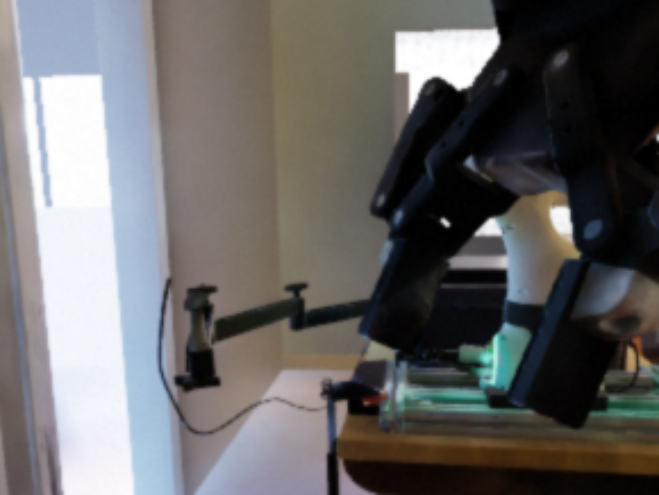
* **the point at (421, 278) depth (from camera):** 22.2cm
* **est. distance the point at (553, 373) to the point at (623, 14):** 9.9cm
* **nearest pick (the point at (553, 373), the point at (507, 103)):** the point at (553, 373)
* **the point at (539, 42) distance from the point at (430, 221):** 6.8cm
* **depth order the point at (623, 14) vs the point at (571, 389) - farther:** the point at (623, 14)
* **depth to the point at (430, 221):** 22.6cm
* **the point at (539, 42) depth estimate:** 19.9cm
